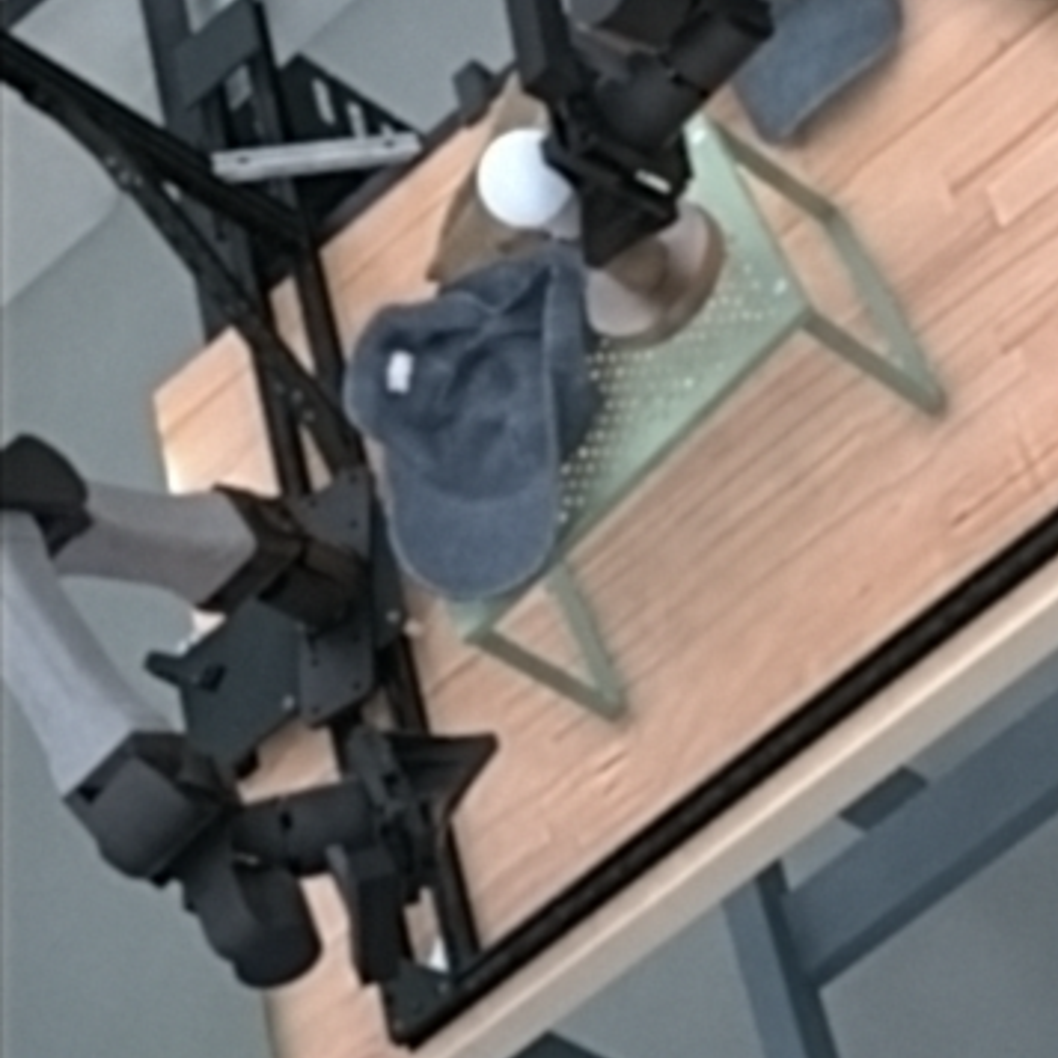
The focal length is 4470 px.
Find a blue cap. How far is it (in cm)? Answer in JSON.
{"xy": [468, 372], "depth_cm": 298.3}
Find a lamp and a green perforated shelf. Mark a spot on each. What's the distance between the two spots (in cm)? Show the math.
Lamp: at (655, 304), depth ≈ 278.1 cm
Green perforated shelf: at (705, 135), depth ≈ 295.5 cm
Difference across the image ≈ 11.3 cm
Depth difference = 295.5 - 278.1 = 17.4 cm
Straight-line distance = √(difference across the image² + depth difference²) = √(11.3² + 17.4²) = 20.7 cm
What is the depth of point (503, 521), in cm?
288.4
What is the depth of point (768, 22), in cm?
267.1
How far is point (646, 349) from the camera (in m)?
2.79
